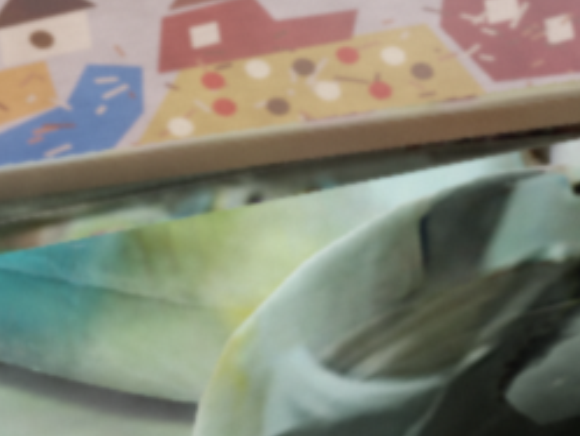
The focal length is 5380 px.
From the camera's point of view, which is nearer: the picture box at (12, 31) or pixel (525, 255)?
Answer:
the picture box at (12, 31)
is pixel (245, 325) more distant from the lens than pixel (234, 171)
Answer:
yes
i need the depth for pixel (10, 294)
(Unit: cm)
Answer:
131 cm
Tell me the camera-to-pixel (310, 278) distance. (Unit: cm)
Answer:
121 cm
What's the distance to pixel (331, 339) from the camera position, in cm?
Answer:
119 cm
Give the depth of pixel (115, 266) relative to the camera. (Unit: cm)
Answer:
129 cm
